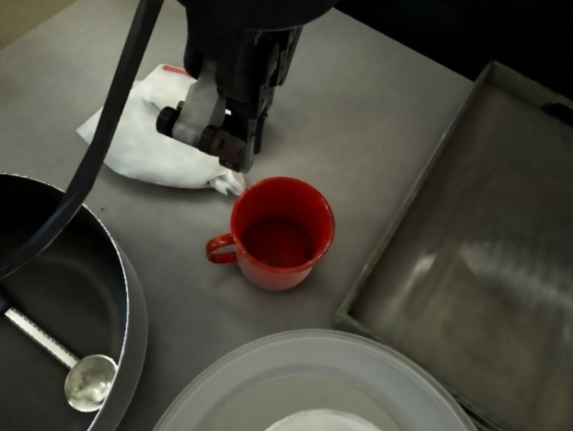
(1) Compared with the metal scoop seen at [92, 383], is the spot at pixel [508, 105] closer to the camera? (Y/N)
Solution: N
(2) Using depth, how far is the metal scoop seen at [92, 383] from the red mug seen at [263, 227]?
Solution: approximately 20.8 cm
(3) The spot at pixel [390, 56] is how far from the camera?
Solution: approximately 55.9 cm
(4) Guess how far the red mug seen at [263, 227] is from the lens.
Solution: approximately 42.6 cm
